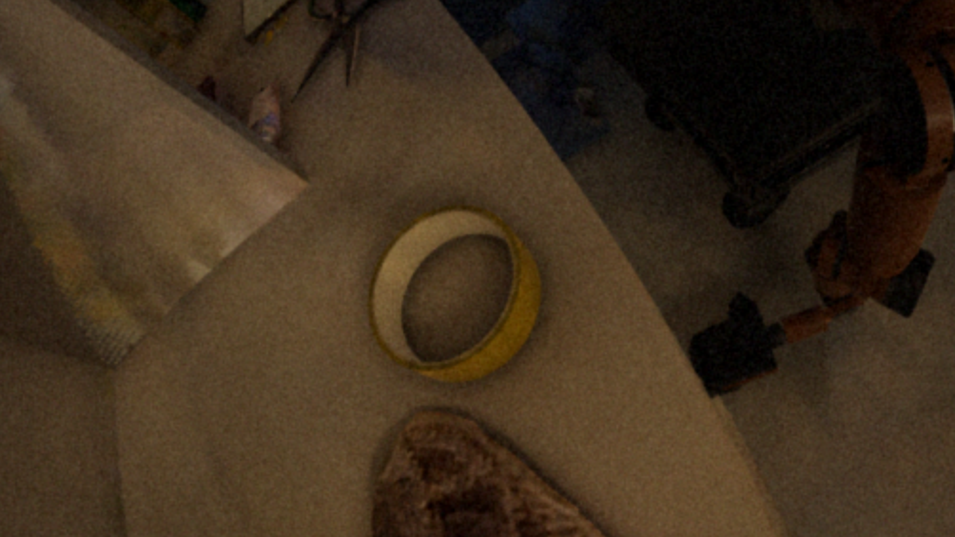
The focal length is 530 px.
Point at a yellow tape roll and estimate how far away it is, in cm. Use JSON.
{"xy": [430, 237], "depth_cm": 26.7}
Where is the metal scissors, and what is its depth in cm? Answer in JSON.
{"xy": [352, 29], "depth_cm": 38.3}
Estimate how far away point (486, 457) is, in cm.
22.1
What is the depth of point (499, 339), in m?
0.221
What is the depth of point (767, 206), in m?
0.995
